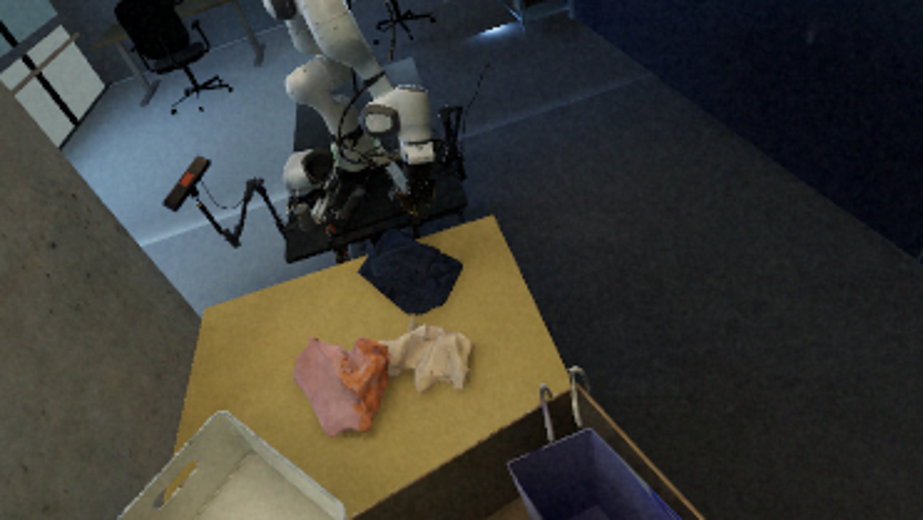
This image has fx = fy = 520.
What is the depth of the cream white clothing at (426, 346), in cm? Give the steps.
Real span ≈ 13.9 cm
Opposite edges: (415, 384), (433, 326)
Span in the image = √((433 − 415)² + (384 − 326)²) = 61 px
Distance = focal length × real span / span in the image = 520 × 13.9 / 61 = 118.5 cm
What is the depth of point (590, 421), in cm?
80.2
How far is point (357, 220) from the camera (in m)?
1.658
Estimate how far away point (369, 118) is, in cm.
128.8
